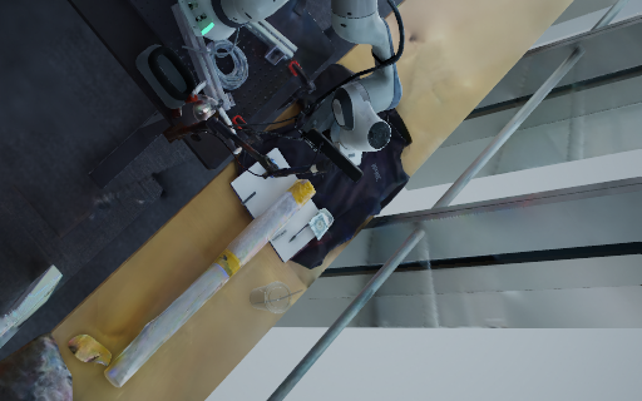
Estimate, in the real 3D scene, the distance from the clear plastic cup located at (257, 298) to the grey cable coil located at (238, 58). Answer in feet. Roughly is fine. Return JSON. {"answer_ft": 2}
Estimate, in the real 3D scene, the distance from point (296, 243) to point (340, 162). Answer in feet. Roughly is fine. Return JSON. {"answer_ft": 2}
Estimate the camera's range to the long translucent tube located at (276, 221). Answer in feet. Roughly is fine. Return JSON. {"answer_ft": 10}
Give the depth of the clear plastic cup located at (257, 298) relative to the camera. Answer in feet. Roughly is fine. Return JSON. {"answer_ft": 10}
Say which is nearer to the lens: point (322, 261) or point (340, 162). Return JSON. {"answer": "point (340, 162)"}
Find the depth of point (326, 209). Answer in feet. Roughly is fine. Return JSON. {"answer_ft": 11}
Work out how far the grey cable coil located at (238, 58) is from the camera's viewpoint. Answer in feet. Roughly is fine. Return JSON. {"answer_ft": 10}
